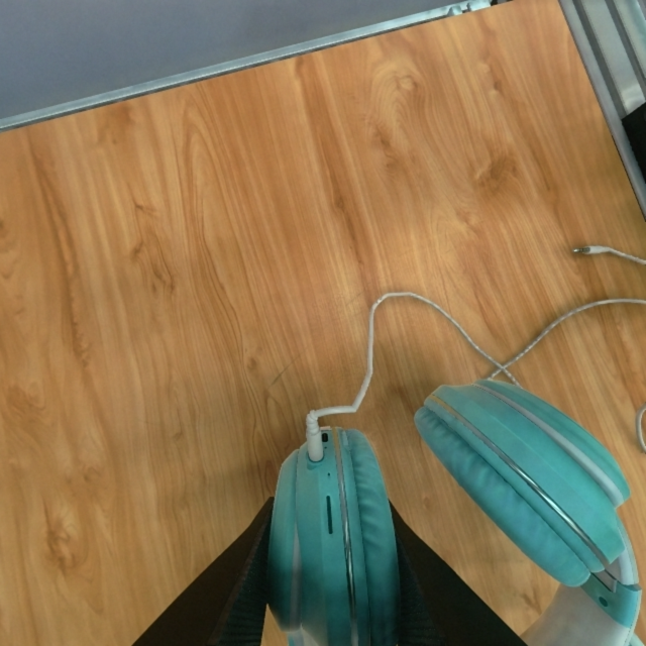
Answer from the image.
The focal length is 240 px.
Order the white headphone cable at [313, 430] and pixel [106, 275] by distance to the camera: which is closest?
I'd say the white headphone cable at [313, 430].
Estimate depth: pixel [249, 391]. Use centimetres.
Roughly 20.1 centimetres from the viewpoint.
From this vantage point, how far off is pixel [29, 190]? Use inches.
I'd say 8.4 inches.
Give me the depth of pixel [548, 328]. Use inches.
Close to 7.9 inches.
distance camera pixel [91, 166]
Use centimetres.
Roughly 21.4 centimetres.
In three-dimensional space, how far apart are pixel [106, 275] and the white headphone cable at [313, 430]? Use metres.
Approximately 0.230 metres.
